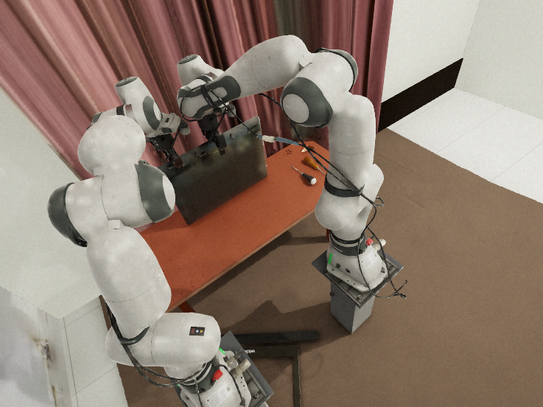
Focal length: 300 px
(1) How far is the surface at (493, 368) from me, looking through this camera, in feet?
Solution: 4.1
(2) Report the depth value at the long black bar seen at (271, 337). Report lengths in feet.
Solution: 4.7
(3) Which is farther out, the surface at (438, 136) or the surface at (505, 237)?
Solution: surface at (438, 136)
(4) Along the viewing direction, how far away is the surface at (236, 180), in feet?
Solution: 4.5
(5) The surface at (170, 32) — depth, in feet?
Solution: 3.5
